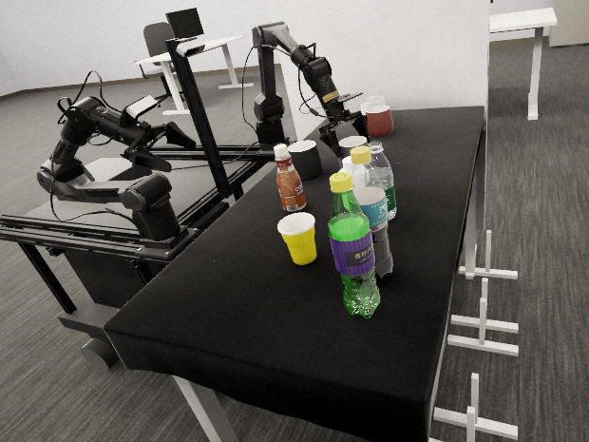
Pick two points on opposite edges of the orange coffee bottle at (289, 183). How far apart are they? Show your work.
True size ≈ 16.8 cm
Edges: (278, 144), (297, 211)
Size in the image = sqrt((297 - 278)^2 + (211 - 144)^2) = 70 px
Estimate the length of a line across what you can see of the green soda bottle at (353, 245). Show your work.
True size ≈ 5.9 cm
Edges: (331, 249), (372, 242)
Size in the image = sqrt((372 - 331)^2 + (249 - 242)^2) = 42 px
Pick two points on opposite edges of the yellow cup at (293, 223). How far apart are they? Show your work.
True size ≈ 6.9 cm
Edges: (278, 223), (313, 223)
Size in the image = 313 - 278 = 35 px
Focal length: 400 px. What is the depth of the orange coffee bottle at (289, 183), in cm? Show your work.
Depth = focal length * true size / size in the image = 400 * 16.8 / 70 = 96.0 cm
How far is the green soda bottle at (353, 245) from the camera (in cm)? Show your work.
Depth = focal length * true size / size in the image = 400 * 5.9 / 42 = 56.2 cm
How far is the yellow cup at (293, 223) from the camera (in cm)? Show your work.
Depth = focal length * true size / size in the image = 400 * 6.9 / 35 = 78.9 cm
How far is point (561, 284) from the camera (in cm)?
164.7
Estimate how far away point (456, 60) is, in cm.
140.3
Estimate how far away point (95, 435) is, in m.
1.393
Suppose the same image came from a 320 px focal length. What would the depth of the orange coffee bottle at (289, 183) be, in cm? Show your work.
Depth = focal length * true size / size in the image = 320 * 16.8 / 70 = 76.8 cm
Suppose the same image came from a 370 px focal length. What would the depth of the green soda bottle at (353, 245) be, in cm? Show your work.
Depth = focal length * true size / size in the image = 370 * 5.9 / 42 = 52.0 cm
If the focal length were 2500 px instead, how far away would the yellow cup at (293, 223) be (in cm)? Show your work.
Depth = focal length * true size / size in the image = 2500 * 6.9 / 35 = 492.9 cm
